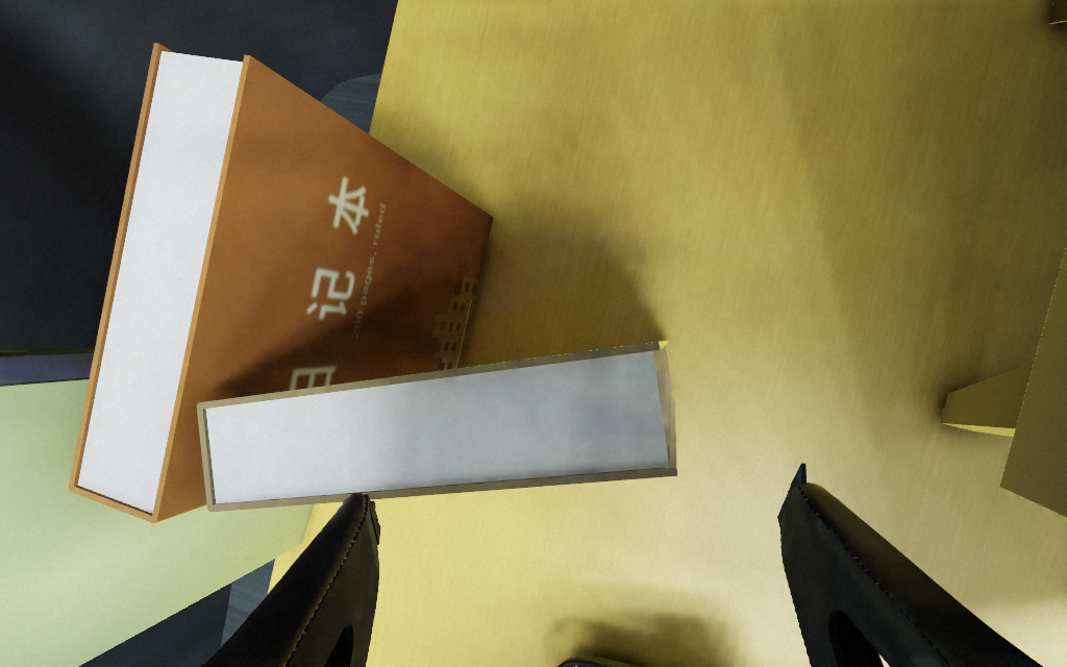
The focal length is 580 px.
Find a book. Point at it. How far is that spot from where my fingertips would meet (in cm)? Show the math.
Where the fingertips would meet: at (582, 510), depth ≈ 10.3 cm
Book: at (418, 438), depth ≈ 18.4 cm
Ahead = object depth - fingertip depth = 18.4 - 10.3 = 8.1 cm
Right of the fingertips ≈ -4.5 cm
Down from the fingertips ≈ 0.2 cm
Total distance = √(ahead² + right² + down²) = √(8.1² + (-4.5)² + 0.2²) = 9.3 cm
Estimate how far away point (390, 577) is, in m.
0.476
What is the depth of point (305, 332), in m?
0.261
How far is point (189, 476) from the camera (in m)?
0.214
